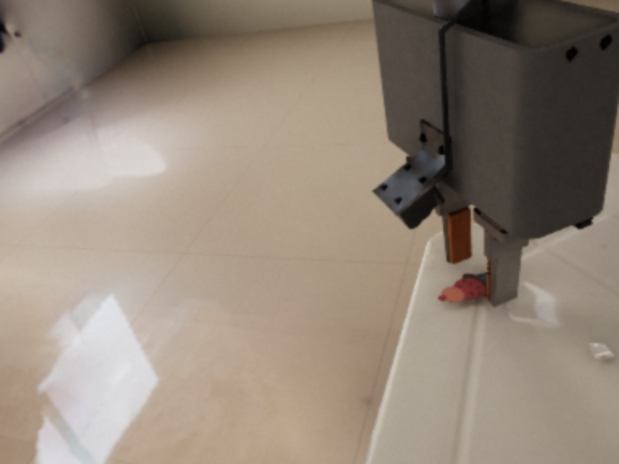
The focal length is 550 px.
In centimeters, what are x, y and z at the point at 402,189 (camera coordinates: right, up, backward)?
(4.8, 2.2, -28.4)

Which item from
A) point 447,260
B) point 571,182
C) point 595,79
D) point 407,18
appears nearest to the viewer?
point 595,79

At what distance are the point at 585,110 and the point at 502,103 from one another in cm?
3.1

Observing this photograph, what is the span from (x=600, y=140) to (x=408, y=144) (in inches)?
4.38

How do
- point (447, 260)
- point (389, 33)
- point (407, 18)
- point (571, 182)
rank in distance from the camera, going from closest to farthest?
1. point (571, 182)
2. point (407, 18)
3. point (389, 33)
4. point (447, 260)

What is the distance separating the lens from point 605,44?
0.199 meters

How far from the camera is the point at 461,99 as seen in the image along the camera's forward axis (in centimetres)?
24.4

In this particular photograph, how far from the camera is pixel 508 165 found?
0.227 metres

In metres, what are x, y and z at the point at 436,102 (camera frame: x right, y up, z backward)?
(0.061, 0.062, -0.267)

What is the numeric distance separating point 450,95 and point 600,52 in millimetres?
66

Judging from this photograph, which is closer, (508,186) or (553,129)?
(553,129)

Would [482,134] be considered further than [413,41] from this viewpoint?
No

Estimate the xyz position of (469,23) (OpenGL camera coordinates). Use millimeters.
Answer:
(67, 87, -233)

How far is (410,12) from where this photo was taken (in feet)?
0.864

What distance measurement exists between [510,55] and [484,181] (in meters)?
0.063

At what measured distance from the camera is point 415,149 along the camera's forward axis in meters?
0.308

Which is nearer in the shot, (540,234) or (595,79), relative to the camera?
(595,79)

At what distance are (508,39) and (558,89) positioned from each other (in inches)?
1.05

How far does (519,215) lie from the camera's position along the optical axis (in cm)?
23.4

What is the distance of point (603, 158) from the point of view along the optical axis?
0.227m

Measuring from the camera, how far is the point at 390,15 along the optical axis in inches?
11.03

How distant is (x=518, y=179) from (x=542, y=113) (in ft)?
0.099

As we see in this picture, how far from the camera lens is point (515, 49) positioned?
199mm
